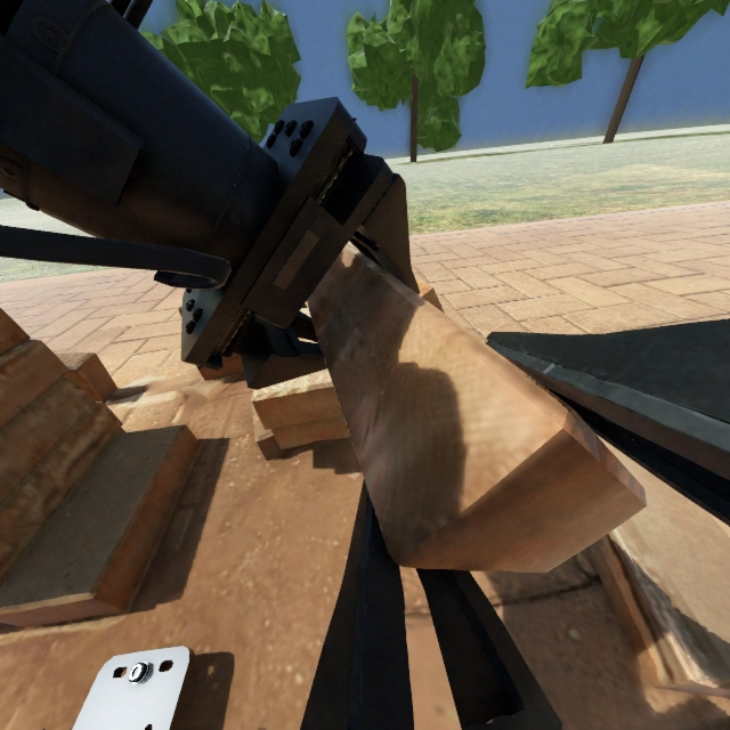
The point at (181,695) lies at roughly 0.198 m from the camera.
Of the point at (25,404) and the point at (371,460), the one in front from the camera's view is the point at (371,460).
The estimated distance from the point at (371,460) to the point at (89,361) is 0.652 m.
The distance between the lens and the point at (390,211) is 0.099 m.
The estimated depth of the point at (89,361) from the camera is 0.490 m.
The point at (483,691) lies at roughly 0.061 m from the camera.
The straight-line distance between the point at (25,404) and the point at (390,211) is 0.426 m.
